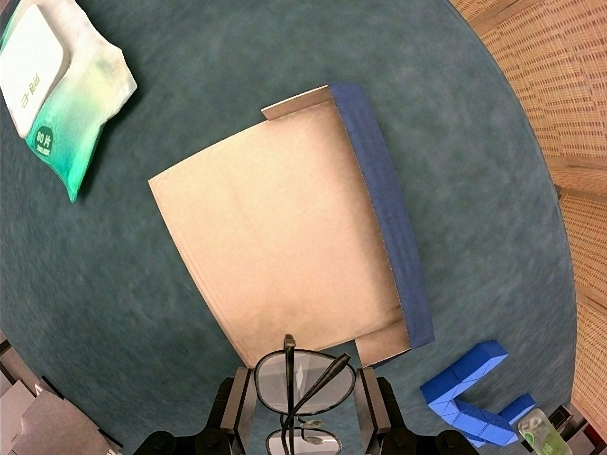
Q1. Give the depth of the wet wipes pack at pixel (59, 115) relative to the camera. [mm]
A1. 106 millimetres

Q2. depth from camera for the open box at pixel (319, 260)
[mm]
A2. 160 millimetres

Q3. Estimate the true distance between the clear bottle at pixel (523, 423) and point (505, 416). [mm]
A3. 111 millimetres

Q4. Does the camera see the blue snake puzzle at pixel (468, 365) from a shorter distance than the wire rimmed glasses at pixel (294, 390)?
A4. no

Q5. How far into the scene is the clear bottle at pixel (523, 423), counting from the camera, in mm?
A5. 226 millimetres

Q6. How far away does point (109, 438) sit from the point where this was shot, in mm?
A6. 233 millimetres

